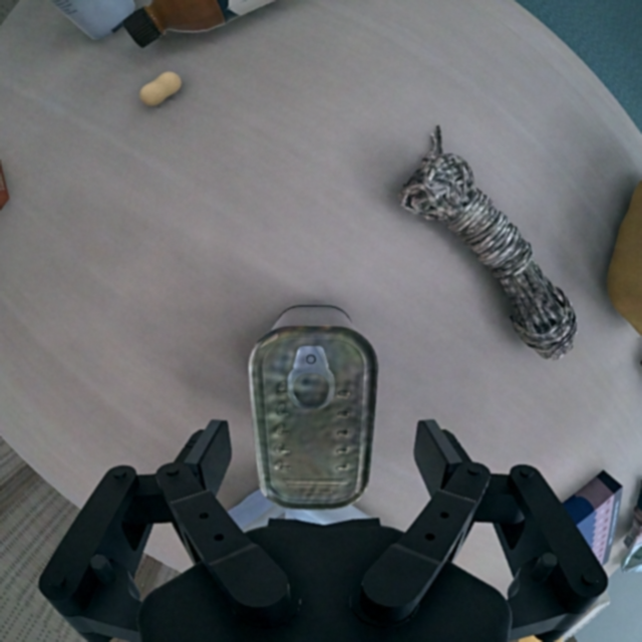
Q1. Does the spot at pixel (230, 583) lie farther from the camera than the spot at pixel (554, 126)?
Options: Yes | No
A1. No

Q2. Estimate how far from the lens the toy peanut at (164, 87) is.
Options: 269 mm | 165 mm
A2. 165 mm

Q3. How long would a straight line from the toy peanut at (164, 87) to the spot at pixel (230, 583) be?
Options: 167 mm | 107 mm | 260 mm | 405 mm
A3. 260 mm

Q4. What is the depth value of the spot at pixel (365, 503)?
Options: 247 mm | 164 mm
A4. 247 mm

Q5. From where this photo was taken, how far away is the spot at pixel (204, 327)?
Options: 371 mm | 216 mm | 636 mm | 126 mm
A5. 216 mm

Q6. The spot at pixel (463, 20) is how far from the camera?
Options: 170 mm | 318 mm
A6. 170 mm

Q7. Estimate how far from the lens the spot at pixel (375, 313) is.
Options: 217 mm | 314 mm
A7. 217 mm

